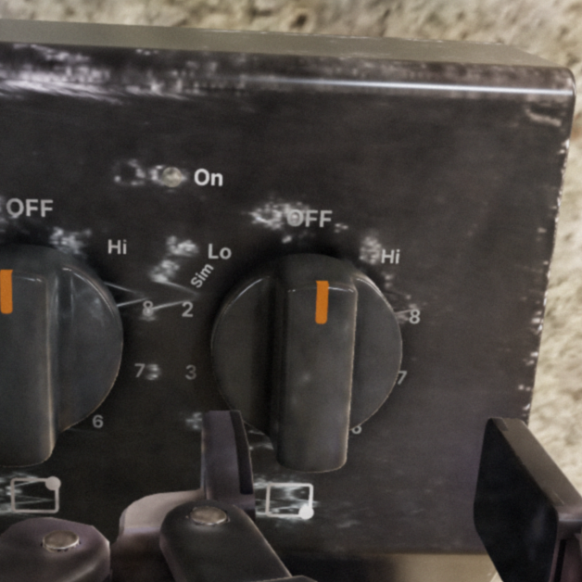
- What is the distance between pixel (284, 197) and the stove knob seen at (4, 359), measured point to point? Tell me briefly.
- Pixel (284, 197) and the stove knob seen at (4, 359) are 8.3 cm apart.
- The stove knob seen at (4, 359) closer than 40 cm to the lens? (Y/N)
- Y
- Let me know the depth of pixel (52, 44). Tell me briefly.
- From the viewpoint of this photo, pixel (52, 44) is 24.2 cm away.
